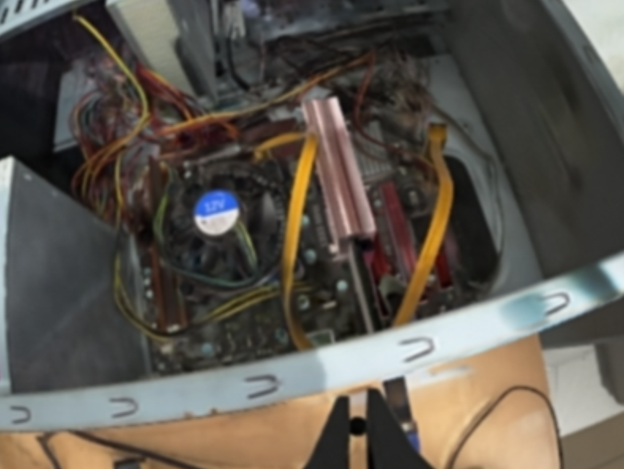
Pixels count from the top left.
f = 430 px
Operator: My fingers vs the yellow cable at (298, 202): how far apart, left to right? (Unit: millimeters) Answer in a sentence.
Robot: Lining my fingers up with the yellow cable at (298, 202) takes a sideways move of 28mm left.
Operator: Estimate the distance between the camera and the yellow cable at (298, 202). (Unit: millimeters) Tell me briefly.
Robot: The depth of the yellow cable at (298, 202) is 228mm.
